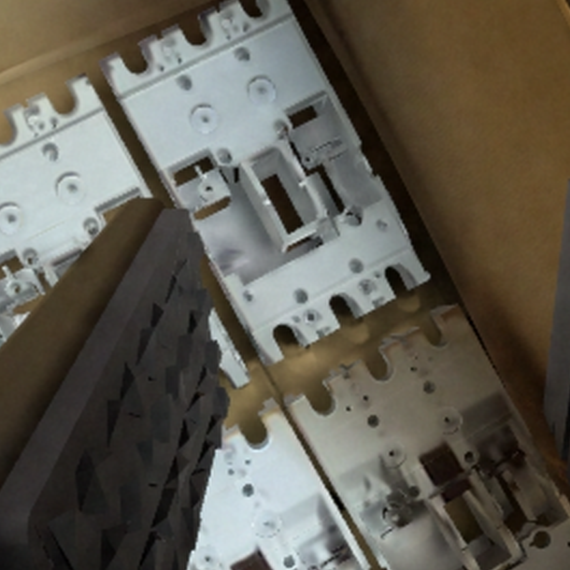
Guess how far the spot at pixel [409, 100] is from the lens.
1: 27.6 centimetres
2: 15.9 centimetres
3: 9.1 centimetres
4: 48.0 centimetres
1
Find the distance between the white plastic cover near [52, 220] and the spot at pixel [474, 233].
1: 7.6 centimetres
2: 15.7 centimetres
3: 32.4 centimetres
2
Is the spot at pixel [558, 201] more than 11 centimetres from where the picture was taken?
1: Yes
2: No
1
